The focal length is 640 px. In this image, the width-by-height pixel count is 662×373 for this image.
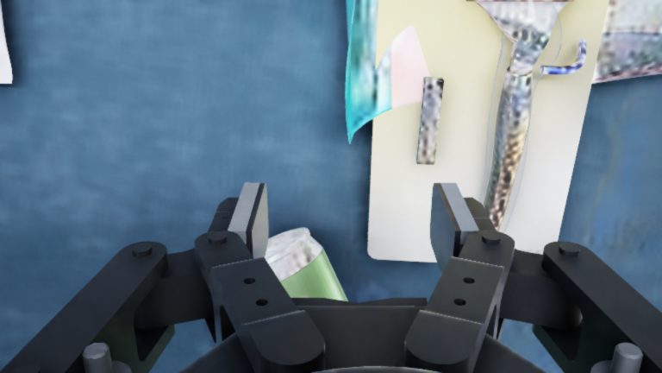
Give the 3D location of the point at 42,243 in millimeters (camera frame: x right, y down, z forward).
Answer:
(-144, 29, 321)

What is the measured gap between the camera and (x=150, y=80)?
0.311m

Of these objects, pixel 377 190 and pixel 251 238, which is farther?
pixel 377 190

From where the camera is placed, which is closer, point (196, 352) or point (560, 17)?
point (560, 17)

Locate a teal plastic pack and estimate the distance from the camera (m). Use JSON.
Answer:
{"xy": [394, 72], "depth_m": 0.276}

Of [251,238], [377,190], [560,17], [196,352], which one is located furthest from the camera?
[196,352]

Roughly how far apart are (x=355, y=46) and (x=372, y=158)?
5.2 centimetres

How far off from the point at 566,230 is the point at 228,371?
0.243m

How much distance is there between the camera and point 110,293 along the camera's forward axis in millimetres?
143

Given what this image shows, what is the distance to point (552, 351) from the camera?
0.160 m

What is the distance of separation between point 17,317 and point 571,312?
277 mm

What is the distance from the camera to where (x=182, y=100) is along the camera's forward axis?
0.312 metres

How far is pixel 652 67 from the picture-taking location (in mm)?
272

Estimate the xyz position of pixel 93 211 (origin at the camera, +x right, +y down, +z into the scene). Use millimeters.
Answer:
(-118, 12, 319)

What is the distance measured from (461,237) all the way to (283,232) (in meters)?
0.152

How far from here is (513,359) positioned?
0.405 ft

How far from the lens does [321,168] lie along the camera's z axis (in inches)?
12.49

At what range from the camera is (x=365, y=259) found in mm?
323
